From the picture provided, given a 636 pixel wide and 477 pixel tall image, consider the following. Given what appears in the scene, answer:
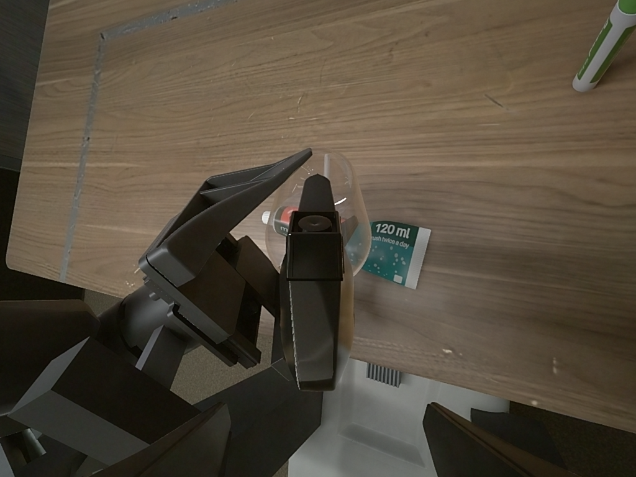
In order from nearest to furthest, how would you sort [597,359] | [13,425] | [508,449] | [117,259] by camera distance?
[508,449], [13,425], [597,359], [117,259]

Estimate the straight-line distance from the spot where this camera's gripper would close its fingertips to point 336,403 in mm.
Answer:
843

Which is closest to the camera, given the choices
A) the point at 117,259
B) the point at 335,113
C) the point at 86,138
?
the point at 335,113

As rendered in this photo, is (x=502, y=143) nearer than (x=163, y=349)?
No

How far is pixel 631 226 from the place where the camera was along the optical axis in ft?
0.844

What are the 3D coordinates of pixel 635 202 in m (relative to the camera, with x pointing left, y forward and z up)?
(-0.255, 0.257, 0.029)

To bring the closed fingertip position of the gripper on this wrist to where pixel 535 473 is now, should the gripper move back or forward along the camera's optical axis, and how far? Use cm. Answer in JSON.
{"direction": "back", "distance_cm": 4.9}

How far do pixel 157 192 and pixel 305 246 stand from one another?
0.478 m

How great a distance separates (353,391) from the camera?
0.866m

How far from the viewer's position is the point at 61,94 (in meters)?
0.631

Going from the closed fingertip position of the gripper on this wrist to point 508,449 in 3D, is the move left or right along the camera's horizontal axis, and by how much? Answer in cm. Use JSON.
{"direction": "right", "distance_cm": 3.7}

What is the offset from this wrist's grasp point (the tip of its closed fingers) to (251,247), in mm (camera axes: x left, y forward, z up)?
(54, 143, 50)

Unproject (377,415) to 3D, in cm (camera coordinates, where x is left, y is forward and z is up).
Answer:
(-15.5, 83.6, -46.1)

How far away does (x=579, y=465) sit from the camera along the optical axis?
0.910m

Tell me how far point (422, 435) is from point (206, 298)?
0.816 m

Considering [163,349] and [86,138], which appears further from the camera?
[86,138]

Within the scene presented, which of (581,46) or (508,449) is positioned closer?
(508,449)

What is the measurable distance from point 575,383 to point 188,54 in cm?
61.6

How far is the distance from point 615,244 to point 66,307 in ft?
1.297

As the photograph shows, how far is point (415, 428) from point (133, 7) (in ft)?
3.507

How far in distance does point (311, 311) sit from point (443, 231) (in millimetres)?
254

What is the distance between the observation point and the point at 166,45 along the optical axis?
0.514 meters

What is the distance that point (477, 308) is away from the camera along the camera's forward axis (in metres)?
0.297

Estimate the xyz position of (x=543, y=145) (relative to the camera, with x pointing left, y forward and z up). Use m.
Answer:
(-0.202, 0.287, 0.083)

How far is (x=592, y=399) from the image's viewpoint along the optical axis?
0.257 metres

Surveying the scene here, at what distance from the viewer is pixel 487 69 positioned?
0.312m

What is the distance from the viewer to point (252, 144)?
0.423 metres
